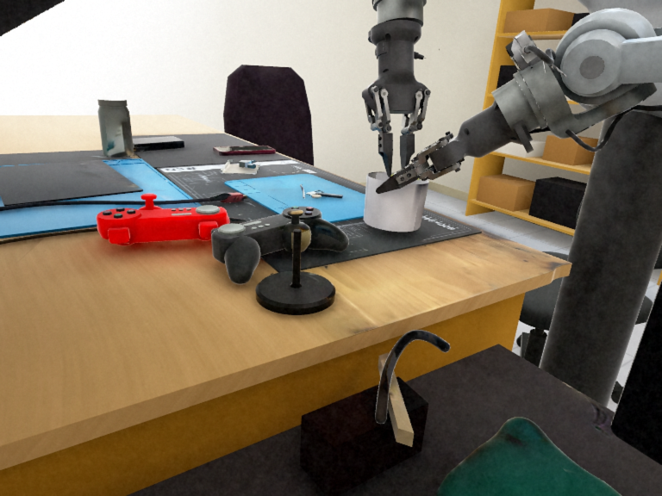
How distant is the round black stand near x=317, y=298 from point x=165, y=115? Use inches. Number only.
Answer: 70.0
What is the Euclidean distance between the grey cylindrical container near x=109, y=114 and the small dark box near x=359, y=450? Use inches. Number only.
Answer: 38.0
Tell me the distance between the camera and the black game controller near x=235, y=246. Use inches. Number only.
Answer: 18.9
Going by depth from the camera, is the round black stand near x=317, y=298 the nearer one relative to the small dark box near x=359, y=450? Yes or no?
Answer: No.
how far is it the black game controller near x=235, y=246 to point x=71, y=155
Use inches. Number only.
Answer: 31.1
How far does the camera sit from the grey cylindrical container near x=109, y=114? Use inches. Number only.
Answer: 40.0
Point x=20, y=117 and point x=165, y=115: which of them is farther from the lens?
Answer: point x=165, y=115
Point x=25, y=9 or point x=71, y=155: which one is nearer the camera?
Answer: point x=25, y=9
